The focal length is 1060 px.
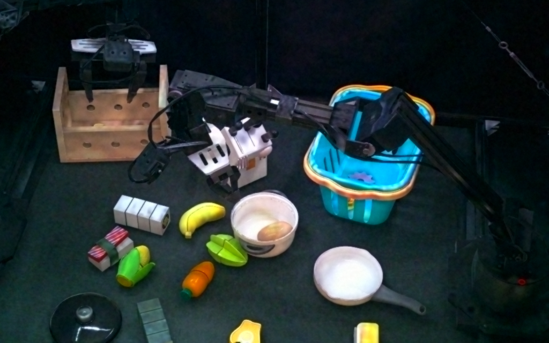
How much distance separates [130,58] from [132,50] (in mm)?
17

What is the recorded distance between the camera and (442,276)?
71.82 inches

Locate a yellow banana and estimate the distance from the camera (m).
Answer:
(198, 215), 1.871 m

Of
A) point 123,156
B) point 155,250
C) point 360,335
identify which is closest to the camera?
point 360,335

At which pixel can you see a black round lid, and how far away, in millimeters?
(75, 310), 1738 millimeters

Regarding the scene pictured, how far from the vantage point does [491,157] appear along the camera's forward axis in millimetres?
2037

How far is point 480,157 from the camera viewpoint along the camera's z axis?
2.007 metres

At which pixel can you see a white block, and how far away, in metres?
(135, 207), 1.877 metres

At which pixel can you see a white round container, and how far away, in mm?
(274,210), 1904 mm

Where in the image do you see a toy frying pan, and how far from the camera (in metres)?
(351,272), 1.822 metres

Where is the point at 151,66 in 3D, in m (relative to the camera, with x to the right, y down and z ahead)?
(-0.243, -0.209, 2.105)

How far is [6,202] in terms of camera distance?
74.12 inches

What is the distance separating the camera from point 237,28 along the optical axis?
79.37 inches

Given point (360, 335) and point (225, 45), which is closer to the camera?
point (360, 335)

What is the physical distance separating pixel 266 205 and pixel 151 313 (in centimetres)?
31.1

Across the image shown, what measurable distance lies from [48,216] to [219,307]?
37.2 cm

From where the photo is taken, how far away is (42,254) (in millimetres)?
1845

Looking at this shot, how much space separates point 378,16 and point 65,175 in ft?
2.135

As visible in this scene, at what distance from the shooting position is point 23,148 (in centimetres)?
200.6

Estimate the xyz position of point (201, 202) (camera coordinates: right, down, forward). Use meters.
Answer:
(-0.132, 0.056, 1.939)

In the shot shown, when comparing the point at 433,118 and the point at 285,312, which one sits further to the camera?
the point at 433,118

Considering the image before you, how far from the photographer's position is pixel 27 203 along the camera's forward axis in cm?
189.8
